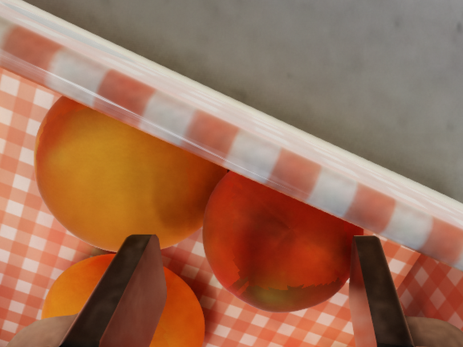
the surface at [115, 173] sideways correction:
3.5 centimeters left
tool-frame planar end effector move to the surface at [347, 26]:
2.7 centimeters right, 5.1 centimeters up
fingertip advance needed to reach the surface at [347, 26]:
4.9 centimeters
